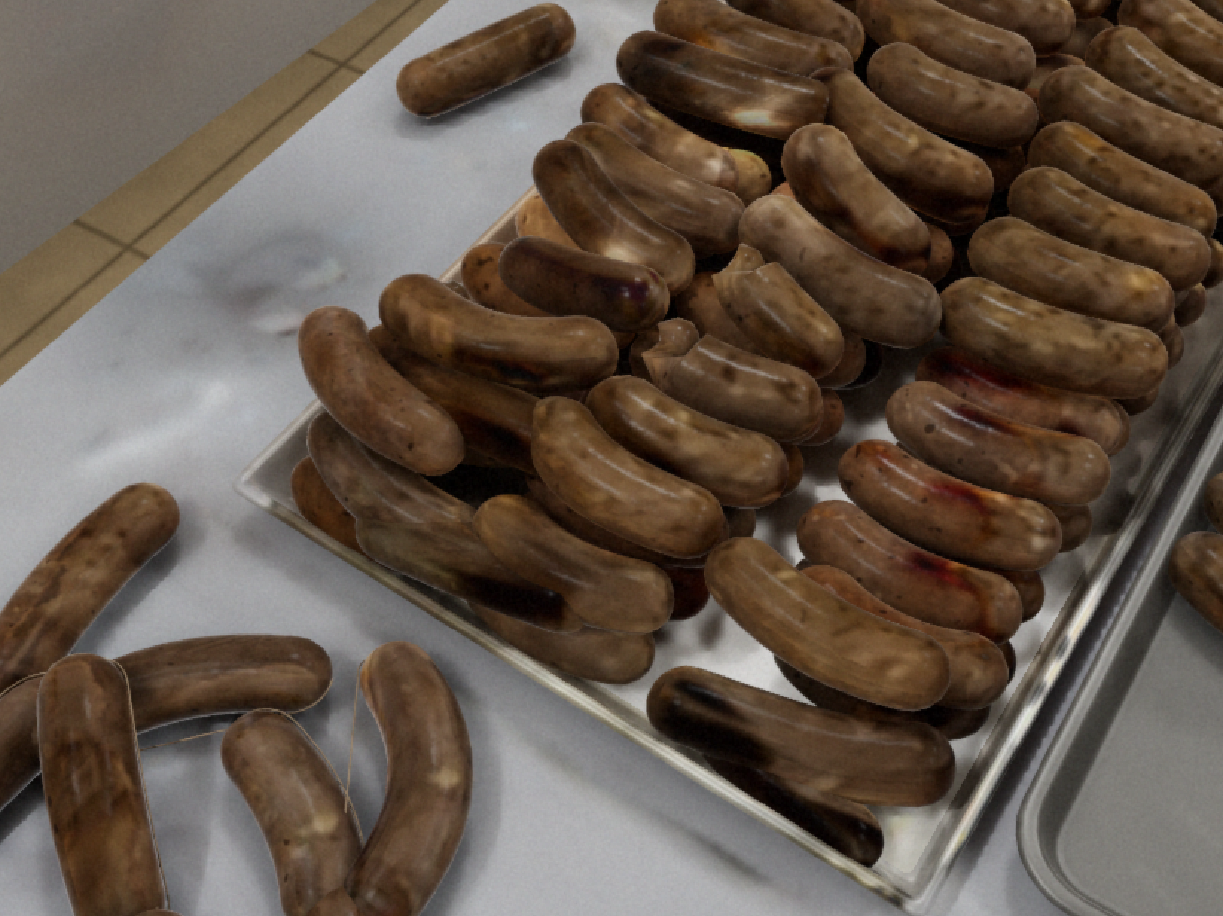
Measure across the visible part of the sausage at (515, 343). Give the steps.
Actual span ≈ 10.9 cm
Opposite edges: (378, 307), (615, 370)
Span in the image = √((615 - 378)² + (370 - 307)²) = 245 px
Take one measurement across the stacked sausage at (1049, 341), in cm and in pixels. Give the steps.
Actual span ≈ 3.3 cm
Opposite edges: (1037, 383), (1060, 309)
Span in the image = √((1060 - 1037)² + (383 - 309)²) = 77 px
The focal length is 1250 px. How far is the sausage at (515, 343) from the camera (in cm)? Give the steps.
Depth = focal length · actual span / span in the image = 1250 · 10.9 / 245 = 55.6 cm
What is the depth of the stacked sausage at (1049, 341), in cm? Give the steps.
Depth = focal length · actual span / span in the image = 1250 · 3.3 / 77 = 53.6 cm
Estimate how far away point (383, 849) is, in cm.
47.1
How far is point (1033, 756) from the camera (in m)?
0.523
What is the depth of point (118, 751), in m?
0.477
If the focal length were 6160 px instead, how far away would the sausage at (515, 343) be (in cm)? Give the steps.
Depth = focal length · actual span / span in the image = 6160 · 10.9 / 245 = 274.1 cm
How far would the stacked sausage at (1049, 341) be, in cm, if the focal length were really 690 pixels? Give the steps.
Depth = focal length · actual span / span in the image = 690 · 3.3 / 77 = 29.6 cm
